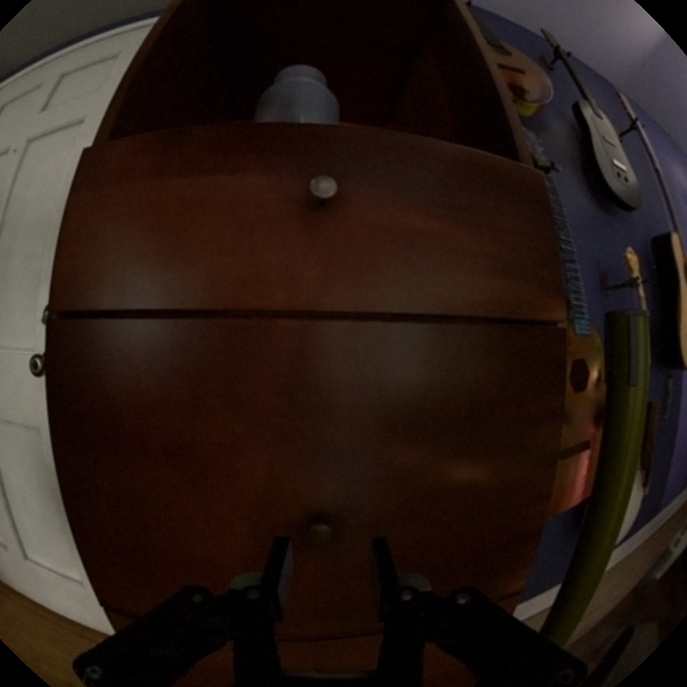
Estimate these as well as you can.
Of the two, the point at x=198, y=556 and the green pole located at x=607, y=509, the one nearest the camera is the point at x=198, y=556.
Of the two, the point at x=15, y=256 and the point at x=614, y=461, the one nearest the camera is the point at x=614, y=461.
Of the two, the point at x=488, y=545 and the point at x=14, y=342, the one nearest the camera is the point at x=488, y=545.
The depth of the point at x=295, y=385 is 6.1 inches.
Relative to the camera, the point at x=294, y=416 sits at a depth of 6.1 inches.
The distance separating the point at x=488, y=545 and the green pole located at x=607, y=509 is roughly 10.6 inches.
